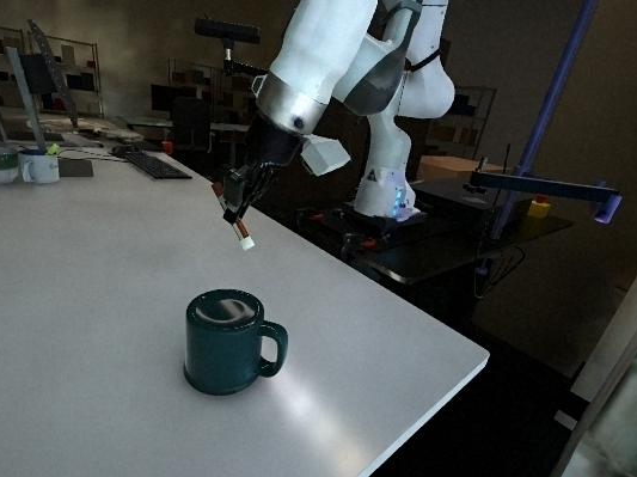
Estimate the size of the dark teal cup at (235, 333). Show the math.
Actual span ≈ 13.1 cm
Edges: (235, 289), (235, 393)
Span in the image = 393 − 289 = 104 px
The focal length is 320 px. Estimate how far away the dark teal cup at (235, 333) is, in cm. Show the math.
Distance from the camera = focal length × actual span ÷ span in the image = 320 × 13.1 ÷ 104 = 40.3 cm
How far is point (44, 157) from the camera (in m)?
1.043
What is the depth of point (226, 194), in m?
0.474
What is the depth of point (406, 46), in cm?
47.9
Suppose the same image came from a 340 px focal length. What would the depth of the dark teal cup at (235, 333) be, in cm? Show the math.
Distance from the camera = focal length × actual span ÷ span in the image = 340 × 13.1 ÷ 104 = 42.8 cm
